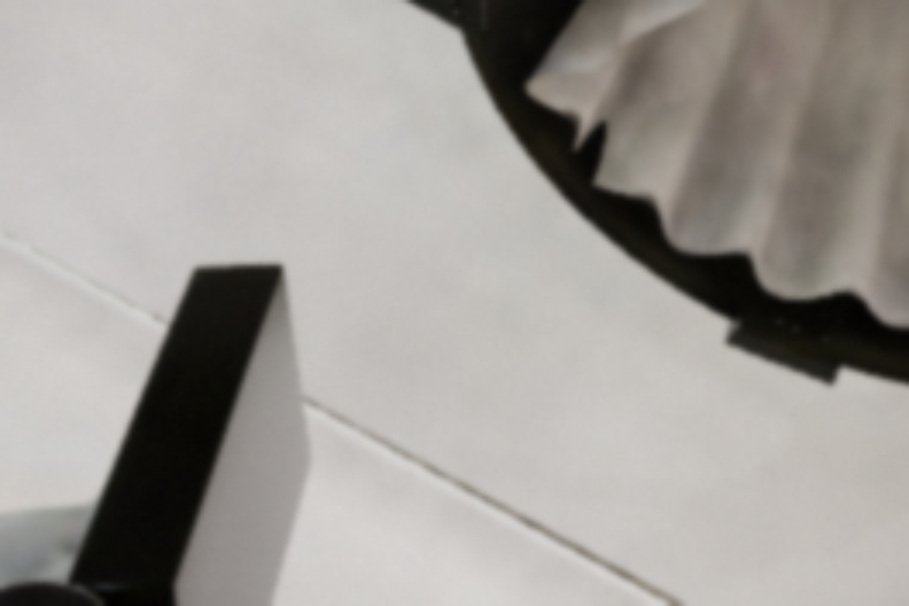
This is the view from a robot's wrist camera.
three-part fingertip move to the surface at x=821, y=315 = right: 1 cm, down: 6 cm and forward: 8 cm
